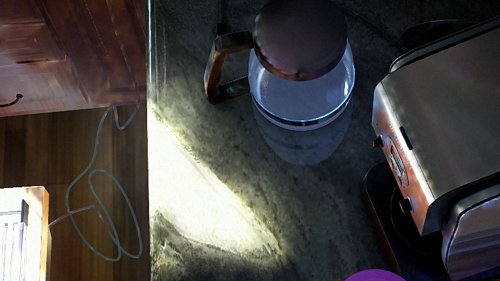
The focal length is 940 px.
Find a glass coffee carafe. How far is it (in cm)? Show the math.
Position in the image: (320, 105)
Endpoints: (204, 74), (353, 86)
Size in pixels = √((353 − 204)² + (86 − 74)²) = 149 px
Real size ≈ 21.5 cm
Distance from the camera = focal length × real size ÷ size in pixels = 940 × 21.5 ÷ 149 = 135.6 cm
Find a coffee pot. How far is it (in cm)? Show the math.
Position in the image: (288, 33)
Endpoints: (252, 36), (347, 36)
Size in pixels = 347 − 252 = 95 px
Real size ≈ 12.8 cm
Distance from the camera = focal length × real size ÷ size in pixels = 940 × 12.8 ÷ 95 = 126.7 cm
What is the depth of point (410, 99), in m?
1.030
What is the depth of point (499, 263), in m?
1.246
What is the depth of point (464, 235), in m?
1.070
